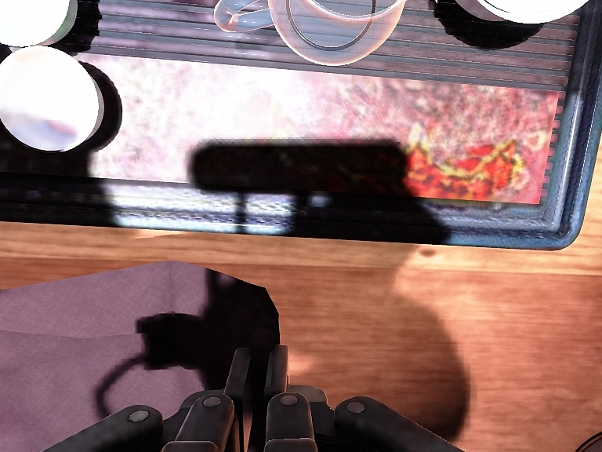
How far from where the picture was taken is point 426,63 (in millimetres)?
270

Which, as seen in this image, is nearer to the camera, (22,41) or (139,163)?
(22,41)

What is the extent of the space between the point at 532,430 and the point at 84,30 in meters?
0.486

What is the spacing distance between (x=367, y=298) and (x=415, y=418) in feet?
0.413

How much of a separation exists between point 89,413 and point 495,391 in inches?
13.18

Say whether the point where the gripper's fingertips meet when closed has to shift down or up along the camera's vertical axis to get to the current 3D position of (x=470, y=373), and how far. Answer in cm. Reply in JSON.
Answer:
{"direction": "down", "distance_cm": 7.5}

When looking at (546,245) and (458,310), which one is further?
(458,310)

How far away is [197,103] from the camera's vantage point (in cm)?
26.1

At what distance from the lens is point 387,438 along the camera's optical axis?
0.097 m

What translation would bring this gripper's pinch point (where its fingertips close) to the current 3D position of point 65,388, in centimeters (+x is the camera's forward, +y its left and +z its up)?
(2.9, 9.4, -1.8)

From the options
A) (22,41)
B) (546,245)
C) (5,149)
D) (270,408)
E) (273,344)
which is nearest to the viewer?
(270,408)

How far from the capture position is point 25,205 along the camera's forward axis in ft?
0.863

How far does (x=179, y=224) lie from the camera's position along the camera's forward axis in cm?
26.6

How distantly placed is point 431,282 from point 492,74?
0.166 metres

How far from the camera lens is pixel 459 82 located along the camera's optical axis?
0.897 ft

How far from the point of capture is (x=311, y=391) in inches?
5.03

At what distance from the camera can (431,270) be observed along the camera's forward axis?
0.344 meters

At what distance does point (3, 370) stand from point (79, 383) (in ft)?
0.104

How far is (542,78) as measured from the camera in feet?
0.893

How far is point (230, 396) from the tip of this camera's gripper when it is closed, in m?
0.039

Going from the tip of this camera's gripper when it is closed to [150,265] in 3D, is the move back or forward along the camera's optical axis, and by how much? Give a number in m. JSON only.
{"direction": "forward", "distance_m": 0.033}

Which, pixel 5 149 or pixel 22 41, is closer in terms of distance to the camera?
pixel 22 41

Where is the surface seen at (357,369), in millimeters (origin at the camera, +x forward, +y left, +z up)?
(358, -49, -125)

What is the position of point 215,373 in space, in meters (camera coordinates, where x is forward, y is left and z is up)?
(0.196, 0.041, -0.071)

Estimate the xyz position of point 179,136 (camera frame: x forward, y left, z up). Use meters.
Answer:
(0.265, 0.079, 0.058)

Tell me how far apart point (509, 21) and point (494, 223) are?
5.24 inches

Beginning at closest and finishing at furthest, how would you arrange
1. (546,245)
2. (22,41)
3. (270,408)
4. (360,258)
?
1. (270,408)
2. (22,41)
3. (546,245)
4. (360,258)
